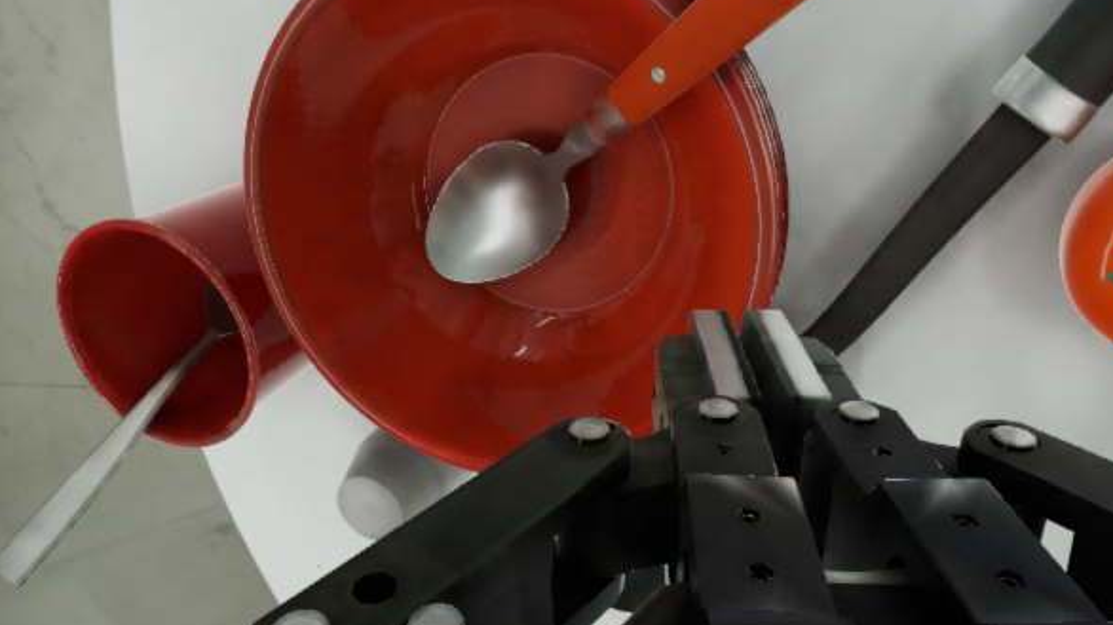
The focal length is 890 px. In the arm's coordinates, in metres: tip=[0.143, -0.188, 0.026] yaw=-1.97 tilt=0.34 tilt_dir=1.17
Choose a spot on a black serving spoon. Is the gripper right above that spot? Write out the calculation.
Black serving spoon: at (1056, 94)
Where the gripper would land: (778, 247)
Error right in the image ≈ 0.060 m
Error up in the image ≈ 0.036 m
Image right, in the arm's axes = (cos(yaw), sin(yaw)) = (cos(-1.97), sin(-1.97)) = (-0.389, -0.921)
Image up, in the arm's axes = (-sin(yaw), cos(yaw)) = (0.921, -0.389)
Move = error right × image right + error up × image up = 0.060 × (-0.389, -0.921) + 0.036 × (0.921, -0.389) = (0.010, -0.069) m
New position = tip + move = (0.143, -0.188) + (0.010, -0.069) = (0.153, -0.257) m
Length of the move = √(0.010² + (-0.069)²) = 0.070 m
Lined up (within 0.02 m)? 0.070 ≥ 0.02, so no
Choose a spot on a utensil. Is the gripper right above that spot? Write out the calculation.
Utensil: at (95, 472)
Where the gripper would land: (778, 247)
Error right in the image ≈ -0.229 m
Error up in the image ≈ -0.104 m
Image right, in the arm's axes = (cos(yaw), sin(yaw)) = (cos(-1.97), sin(-1.97)) = (-0.389, -0.921)
Image up, in the arm's axes = (-sin(yaw), cos(yaw)) = (0.921, -0.389)
Move = error right × image right + error up × image up = -0.229 × (-0.389, -0.921) + (-0.104) × (0.921, -0.389) = (-0.007, 0.251) m
New position = tip + move = (0.143, -0.188) + (-0.007, 0.251) = (0.136, 0.063) m
Length of the move = √((-0.007)² + 0.251²) = 0.251 m
Lined up (within 0.02 m)? 0.251 ≥ 0.02, so no
